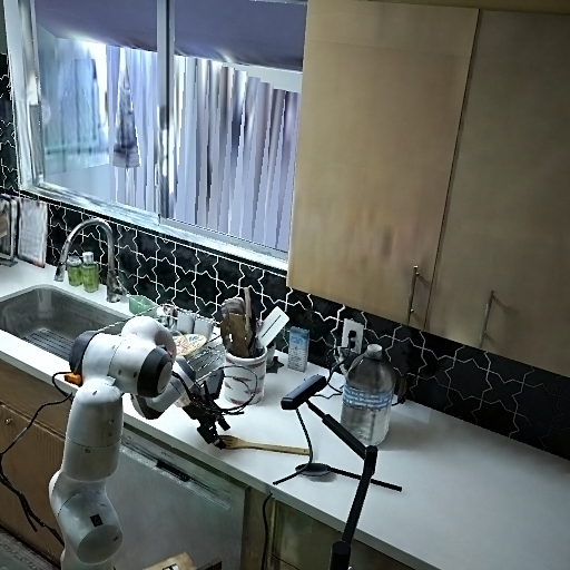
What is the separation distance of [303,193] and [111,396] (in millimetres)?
832

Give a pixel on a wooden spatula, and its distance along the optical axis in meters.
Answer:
(237, 334), 2.096 meters

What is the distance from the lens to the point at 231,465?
1.843m

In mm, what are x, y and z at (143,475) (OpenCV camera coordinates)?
(-461, 620, 2105)

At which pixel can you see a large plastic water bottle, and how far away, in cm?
(362, 418), 192.7 cm

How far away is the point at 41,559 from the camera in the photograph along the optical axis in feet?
8.771

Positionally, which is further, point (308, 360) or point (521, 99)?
point (308, 360)

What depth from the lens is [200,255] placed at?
8.344 feet

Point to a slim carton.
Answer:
(295, 333)

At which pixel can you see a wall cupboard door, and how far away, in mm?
[387,180], 1683 mm

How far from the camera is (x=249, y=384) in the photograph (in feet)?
6.844

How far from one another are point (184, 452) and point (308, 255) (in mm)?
710

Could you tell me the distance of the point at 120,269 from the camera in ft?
9.270

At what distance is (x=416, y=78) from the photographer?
156.3cm

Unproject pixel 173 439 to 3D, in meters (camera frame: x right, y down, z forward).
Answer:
(-0.336, 0.464, 1.949)

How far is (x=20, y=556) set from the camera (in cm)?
268.1

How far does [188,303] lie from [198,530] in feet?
3.101

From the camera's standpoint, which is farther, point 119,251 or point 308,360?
point 119,251

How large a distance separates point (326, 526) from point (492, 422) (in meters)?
0.688

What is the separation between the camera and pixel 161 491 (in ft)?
6.806

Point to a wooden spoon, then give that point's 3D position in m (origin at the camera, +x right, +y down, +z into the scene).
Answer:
(233, 444), at (-0.153, 0.472, 1.915)

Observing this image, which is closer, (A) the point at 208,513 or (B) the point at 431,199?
(B) the point at 431,199
